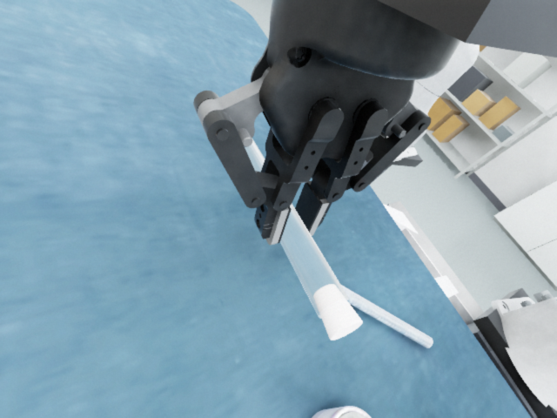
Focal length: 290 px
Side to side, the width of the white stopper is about 1.9 centimeters.
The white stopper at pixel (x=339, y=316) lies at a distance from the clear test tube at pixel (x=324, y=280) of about 2.1 centimeters.
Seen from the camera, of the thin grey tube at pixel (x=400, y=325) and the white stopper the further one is the thin grey tube.
